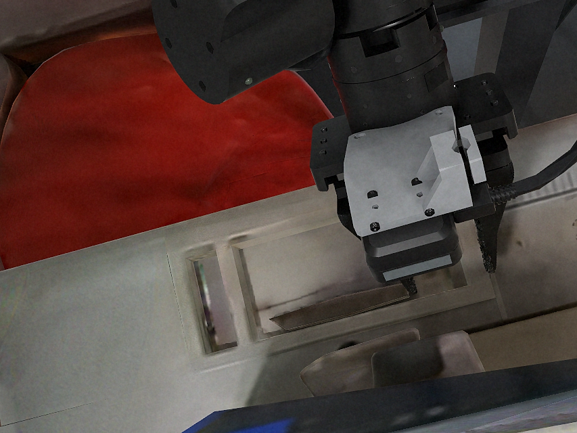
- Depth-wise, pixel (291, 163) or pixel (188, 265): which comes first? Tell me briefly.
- I'd say pixel (188, 265).
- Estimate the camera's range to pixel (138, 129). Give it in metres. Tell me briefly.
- 1.00 m or so.
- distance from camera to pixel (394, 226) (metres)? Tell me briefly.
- Estimated at 0.36 m.
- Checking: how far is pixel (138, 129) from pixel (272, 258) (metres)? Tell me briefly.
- About 0.51 m.
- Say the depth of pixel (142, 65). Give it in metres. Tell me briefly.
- About 1.08 m.
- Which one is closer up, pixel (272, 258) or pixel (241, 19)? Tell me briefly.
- Pixel (241, 19), it seems.
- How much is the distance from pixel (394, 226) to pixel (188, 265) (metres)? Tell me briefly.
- approx 0.21 m
